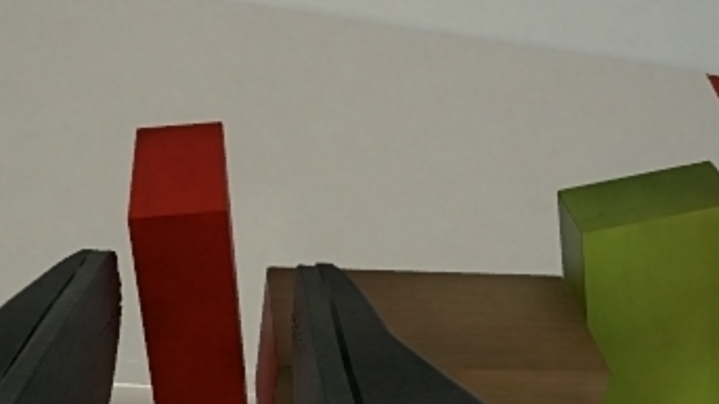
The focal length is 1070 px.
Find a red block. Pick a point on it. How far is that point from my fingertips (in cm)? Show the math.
Where the fingertips would meet: pixel (211, 255), depth ≈ 14.3 cm
Red block: pixel (198, 208), depth ≈ 14.0 cm
Forward = object depth - fingertip depth = 14.0 - 14.3 = -0.3 cm
Right of the fingertips ≈ -0.1 cm
Down from the fingertips ≈ -0.6 cm
Straight-line distance = √(forward² + right² + down²) = √((-0.3)² + (-0.1)² + (-0.6)²) = 0.7 cm
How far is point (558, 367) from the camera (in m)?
0.16
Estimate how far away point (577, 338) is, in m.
0.17
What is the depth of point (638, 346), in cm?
17.4
